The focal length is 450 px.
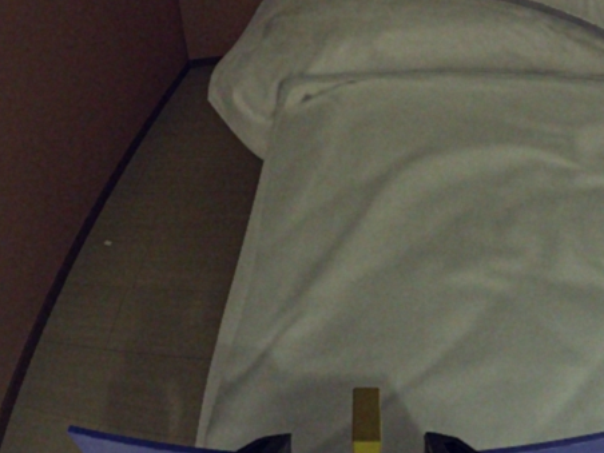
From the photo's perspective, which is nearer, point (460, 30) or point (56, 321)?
point (460, 30)

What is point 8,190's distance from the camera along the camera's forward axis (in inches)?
38.84

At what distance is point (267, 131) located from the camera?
785 mm

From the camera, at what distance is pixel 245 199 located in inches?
55.03

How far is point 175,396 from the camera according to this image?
37.23 inches

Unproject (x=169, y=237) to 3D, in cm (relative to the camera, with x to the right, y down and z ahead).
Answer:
(-39.7, 3.4, 131.1)

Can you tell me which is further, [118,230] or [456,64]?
[118,230]

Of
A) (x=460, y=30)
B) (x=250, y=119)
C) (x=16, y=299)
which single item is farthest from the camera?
(x=16, y=299)

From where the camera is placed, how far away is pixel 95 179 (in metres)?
1.41

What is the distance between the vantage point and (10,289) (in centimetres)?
98.7

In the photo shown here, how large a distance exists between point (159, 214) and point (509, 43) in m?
1.12

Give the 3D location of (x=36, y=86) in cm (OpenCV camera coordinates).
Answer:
(-74.4, -36.8, 106.2)

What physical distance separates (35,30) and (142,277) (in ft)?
2.46

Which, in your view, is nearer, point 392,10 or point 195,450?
point 195,450

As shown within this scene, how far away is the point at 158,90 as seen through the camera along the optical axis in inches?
72.82

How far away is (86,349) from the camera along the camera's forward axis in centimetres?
104.9

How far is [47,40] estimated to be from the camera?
3.532 feet

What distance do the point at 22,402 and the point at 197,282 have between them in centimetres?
58.0

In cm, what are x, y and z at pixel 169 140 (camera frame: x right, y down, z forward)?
(-52.4, -32.5, 169.5)

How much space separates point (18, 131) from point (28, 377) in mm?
624

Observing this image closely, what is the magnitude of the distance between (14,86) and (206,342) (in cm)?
81.3

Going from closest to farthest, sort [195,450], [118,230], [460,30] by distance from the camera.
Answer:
[195,450] < [460,30] < [118,230]

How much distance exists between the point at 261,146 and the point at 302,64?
0.18 m
